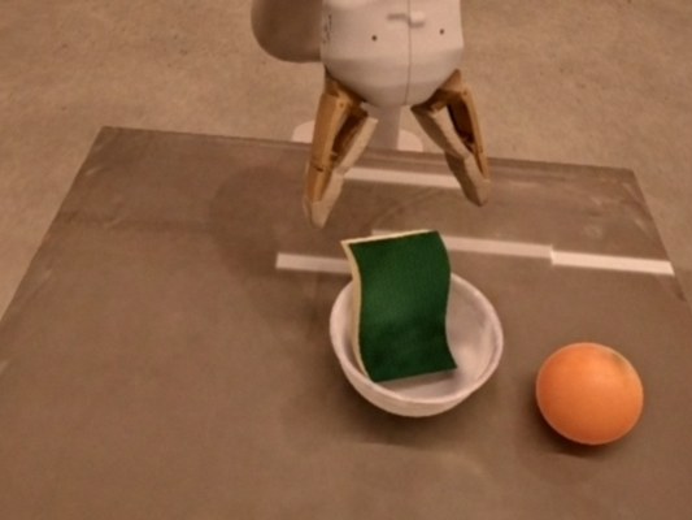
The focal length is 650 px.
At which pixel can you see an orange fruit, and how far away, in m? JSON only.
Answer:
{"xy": [605, 406], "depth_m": 0.457}

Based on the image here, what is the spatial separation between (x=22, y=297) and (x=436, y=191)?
0.417 m

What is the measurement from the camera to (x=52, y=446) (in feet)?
1.546

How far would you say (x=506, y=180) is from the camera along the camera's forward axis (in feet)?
2.367

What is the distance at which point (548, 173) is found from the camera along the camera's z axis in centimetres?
73.4

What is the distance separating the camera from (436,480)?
0.475 m

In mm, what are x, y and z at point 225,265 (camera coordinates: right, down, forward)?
(-112, 5, 605)

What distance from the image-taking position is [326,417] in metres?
0.504

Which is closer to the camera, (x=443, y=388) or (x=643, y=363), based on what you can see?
(x=443, y=388)

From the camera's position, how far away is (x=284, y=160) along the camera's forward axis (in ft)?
2.359

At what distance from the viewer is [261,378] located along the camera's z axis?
52.4 cm

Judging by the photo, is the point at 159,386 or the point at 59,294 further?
the point at 59,294

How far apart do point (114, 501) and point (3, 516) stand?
0.238ft

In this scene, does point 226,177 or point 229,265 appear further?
point 226,177

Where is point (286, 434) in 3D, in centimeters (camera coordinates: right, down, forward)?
(-4.5, 13.2, 49.1)

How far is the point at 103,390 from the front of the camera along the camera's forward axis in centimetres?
50.6

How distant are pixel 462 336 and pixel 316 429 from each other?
0.454 ft

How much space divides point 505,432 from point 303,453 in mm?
157
